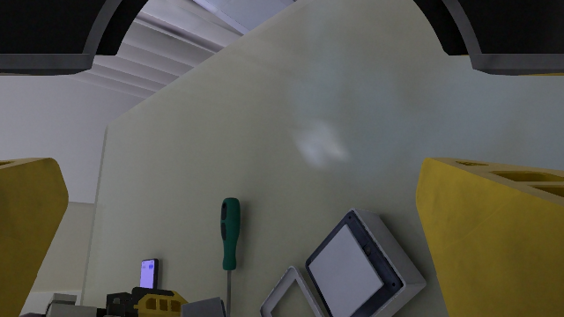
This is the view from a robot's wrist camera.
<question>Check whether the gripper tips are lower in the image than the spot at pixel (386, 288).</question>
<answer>no</answer>
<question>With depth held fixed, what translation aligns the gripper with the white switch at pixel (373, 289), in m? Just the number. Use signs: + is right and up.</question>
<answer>0.085, -0.196</answer>
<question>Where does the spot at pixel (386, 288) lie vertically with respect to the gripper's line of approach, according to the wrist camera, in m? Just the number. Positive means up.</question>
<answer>-0.194</answer>
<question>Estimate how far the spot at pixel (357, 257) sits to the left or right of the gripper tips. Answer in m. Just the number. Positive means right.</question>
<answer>0.076</answer>
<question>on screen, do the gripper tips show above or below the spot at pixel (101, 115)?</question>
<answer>below</answer>
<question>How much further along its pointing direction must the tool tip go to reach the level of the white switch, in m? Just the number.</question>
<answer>0.134</answer>
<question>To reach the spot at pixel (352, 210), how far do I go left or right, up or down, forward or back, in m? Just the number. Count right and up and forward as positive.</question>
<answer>0.076, -0.169, 0.203</answer>
